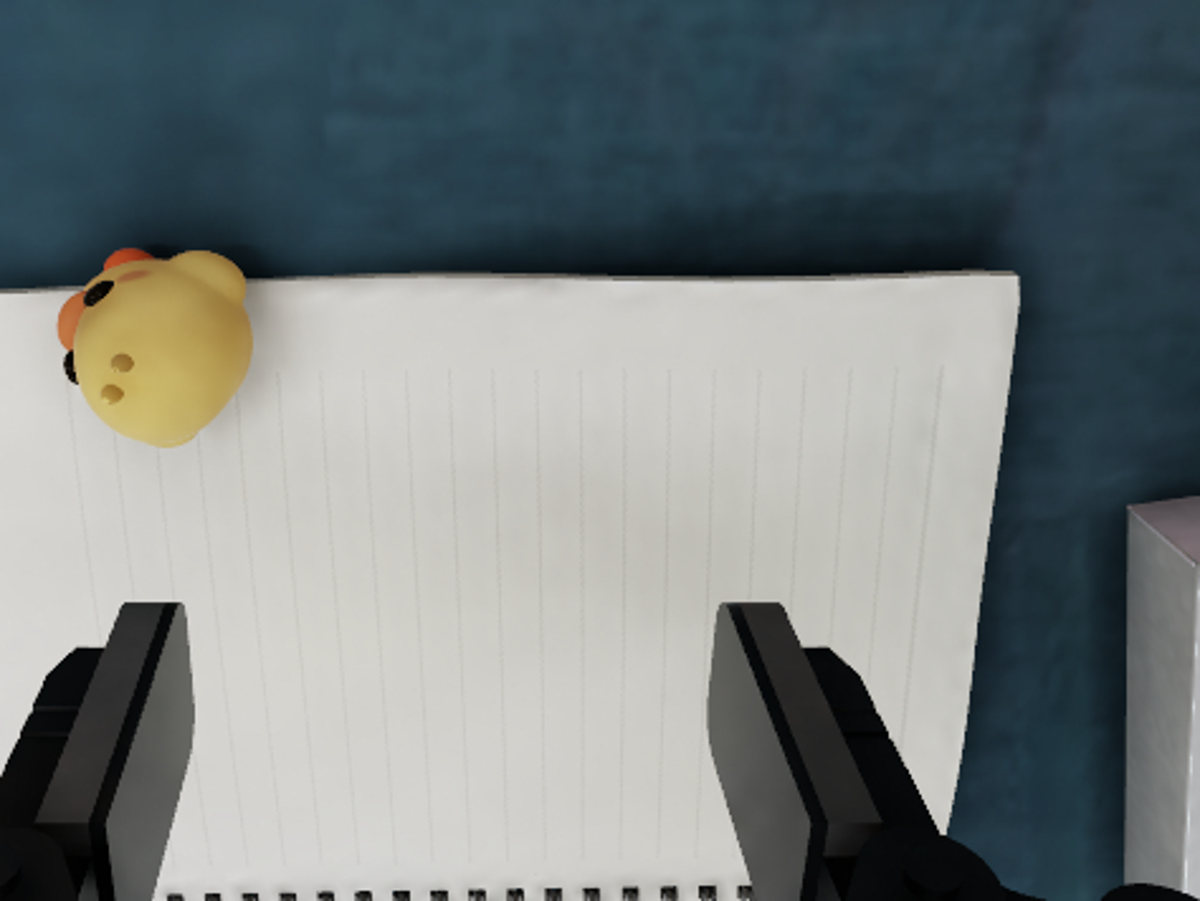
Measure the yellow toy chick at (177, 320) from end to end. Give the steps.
True size ≈ 3.4 cm
Edge pixels: (93, 409), (232, 263)
Apparent size = √((232 − 93)² + (409 − 263)²) = 202 px
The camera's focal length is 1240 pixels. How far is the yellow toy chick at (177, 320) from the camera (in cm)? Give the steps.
Distance from the camera = focal length × true size / apparent size = 1240 × 3.4 / 202 = 20.9 cm
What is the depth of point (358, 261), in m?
0.229
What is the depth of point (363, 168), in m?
0.222
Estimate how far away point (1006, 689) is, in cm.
25.7
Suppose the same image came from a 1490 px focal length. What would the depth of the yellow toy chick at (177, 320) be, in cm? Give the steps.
Distance from the camera = focal length × true size / apparent size = 1490 × 3.4 / 202 = 25.1 cm
